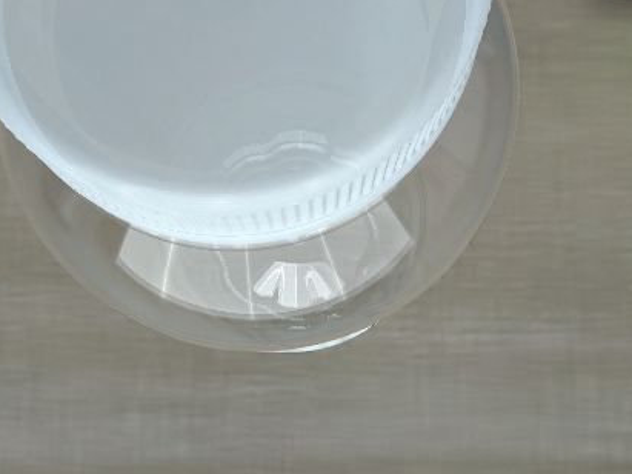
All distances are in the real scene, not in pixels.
point 142,451 / point 565,380 distance:
4.2 in.
point 600,53 / point 528,182 distance:
1.5 in.
point 502,248 / point 31,439 distance:
5.0 in.
camera range to point 276,414:
10.4 in.
viewer distance to point 528,182:
10.6 in.
point 565,380 distance from viewpoint:
10.4 in.
point 502,248 depth value:
10.6 in.
point 600,53 depth value:
10.8 in.
